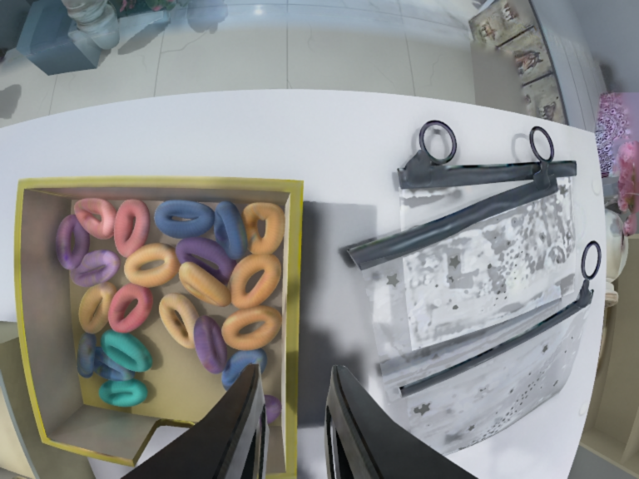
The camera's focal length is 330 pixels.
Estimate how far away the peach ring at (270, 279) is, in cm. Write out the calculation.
Real size ≈ 2.7 cm
Edges: (231, 301), (276, 257)
Size in the image = √((276 - 231)² + (301 - 257)²) = 63 px
Depth = focal length × real size / size in the image = 330 × 2.7 / 63 = 14.1 cm
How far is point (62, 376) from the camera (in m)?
0.11
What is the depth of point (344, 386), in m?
0.08
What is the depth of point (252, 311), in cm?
13.5
